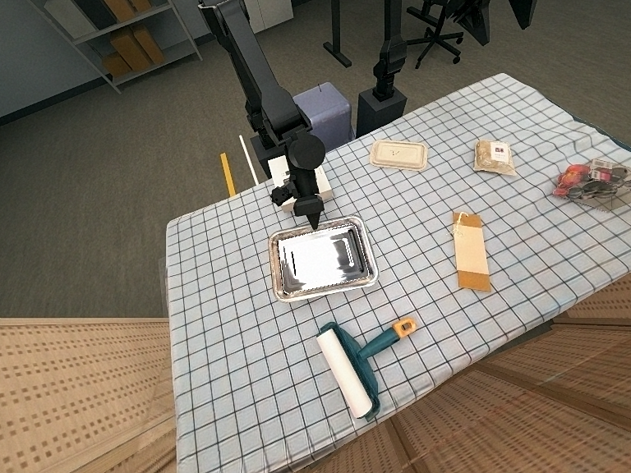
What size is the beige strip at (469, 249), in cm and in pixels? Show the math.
Actual size ≈ 21.1 cm
Opposite edges: (464, 212), (475, 289)
Apparent size = sqrt((475 - 464)^2 + (289 - 212)^2) = 78 px
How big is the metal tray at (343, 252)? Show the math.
Actual size ≈ 25.5 cm
Opposite edges: (270, 268), (372, 247)
Apparent size = sqrt((372 - 270)^2 + (268 - 247)^2) = 104 px
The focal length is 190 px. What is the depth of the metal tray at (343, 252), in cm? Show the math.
Distance = focal length * actual size / apparent size = 190 * 25.5 / 104 = 46.6 cm
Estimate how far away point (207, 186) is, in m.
1.725
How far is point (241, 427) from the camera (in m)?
0.415
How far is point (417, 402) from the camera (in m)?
0.886
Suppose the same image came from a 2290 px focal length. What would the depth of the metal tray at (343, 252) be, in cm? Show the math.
Distance = focal length * actual size / apparent size = 2290 * 25.5 / 104 = 561.5 cm
